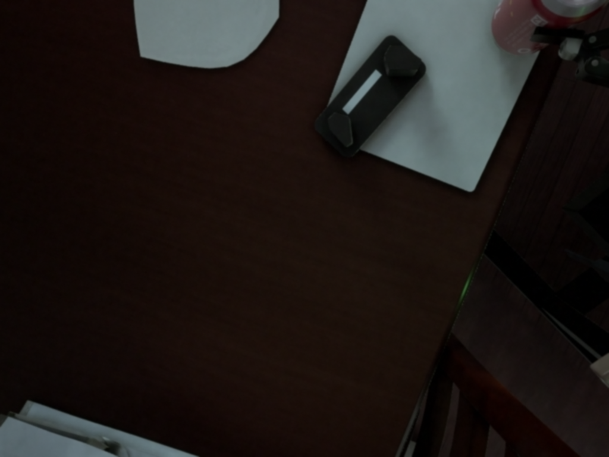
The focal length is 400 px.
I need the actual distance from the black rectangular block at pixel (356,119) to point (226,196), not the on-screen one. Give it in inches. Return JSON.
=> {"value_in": 7.6}
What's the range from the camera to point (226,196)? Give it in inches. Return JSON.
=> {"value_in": 20.5}
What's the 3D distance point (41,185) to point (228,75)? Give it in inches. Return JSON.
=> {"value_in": 12.1}
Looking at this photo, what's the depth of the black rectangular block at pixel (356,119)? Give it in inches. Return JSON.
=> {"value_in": 18.2}
